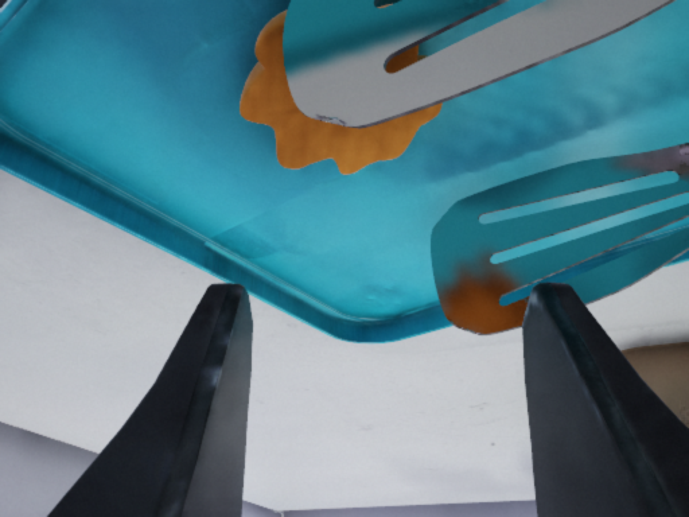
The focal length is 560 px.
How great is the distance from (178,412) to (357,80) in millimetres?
54

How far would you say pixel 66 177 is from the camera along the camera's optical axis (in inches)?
6.35

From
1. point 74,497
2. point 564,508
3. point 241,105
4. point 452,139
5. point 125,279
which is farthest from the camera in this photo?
point 125,279

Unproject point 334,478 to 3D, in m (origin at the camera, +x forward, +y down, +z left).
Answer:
(0.647, 0.254, 0.012)

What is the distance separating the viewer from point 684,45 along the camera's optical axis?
12.8 centimetres

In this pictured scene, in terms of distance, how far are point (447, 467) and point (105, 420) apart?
0.35 m

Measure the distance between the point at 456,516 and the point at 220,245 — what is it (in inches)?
32.68

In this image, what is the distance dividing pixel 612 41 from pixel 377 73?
7.5cm

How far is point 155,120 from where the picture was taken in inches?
5.79

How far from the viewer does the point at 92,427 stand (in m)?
0.44

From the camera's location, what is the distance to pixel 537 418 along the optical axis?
0.10m

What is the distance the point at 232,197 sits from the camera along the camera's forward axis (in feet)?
0.58

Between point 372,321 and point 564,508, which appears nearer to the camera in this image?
point 564,508

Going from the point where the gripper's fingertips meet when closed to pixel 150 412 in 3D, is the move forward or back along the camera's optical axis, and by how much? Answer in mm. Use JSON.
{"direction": "back", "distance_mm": 34}

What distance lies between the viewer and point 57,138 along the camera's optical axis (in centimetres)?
15.2

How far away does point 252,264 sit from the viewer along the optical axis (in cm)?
21.2

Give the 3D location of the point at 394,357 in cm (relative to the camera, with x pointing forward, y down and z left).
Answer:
(31.0, 5.5, -2.8)

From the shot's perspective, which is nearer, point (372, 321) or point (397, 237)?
point (397, 237)

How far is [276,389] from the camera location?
359 mm

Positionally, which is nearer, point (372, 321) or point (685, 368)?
point (372, 321)

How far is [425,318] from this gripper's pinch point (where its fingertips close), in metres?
0.14

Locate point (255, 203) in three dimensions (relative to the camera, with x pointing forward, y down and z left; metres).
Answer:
(0.179, -0.017, 0.029)

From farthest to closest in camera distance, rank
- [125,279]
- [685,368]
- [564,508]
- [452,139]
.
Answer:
[685,368], [125,279], [452,139], [564,508]

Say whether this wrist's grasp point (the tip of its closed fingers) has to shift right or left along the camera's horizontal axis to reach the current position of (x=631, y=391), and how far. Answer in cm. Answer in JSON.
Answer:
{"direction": "right", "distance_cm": 3.3}

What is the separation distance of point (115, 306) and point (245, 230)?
97 mm

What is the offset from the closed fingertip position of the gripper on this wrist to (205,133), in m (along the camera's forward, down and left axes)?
(0.040, -0.048, 0.046)

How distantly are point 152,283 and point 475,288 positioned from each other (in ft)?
0.47
